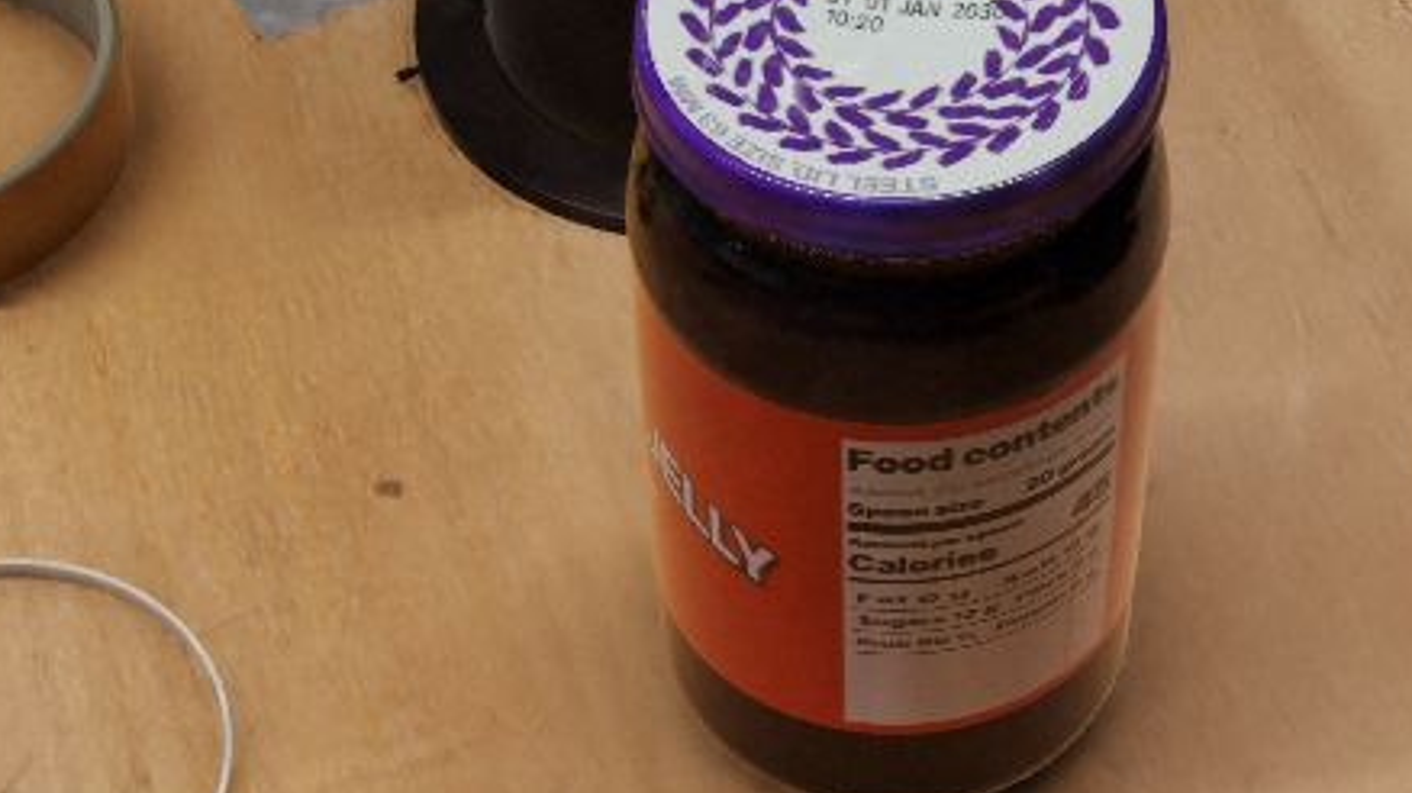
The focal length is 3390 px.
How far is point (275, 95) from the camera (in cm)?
59.9
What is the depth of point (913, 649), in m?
0.466
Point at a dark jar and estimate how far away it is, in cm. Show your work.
Position in the image: (868, 481)
Endpoints: (644, 464), (1146, 464)
Apparent size = 1146 − 644 = 502 px
Real size ≈ 6.9 cm
Depth = focal length × real size / apparent size = 3390 × 6.9 / 502 = 46.6 cm
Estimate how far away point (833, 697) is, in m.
0.478
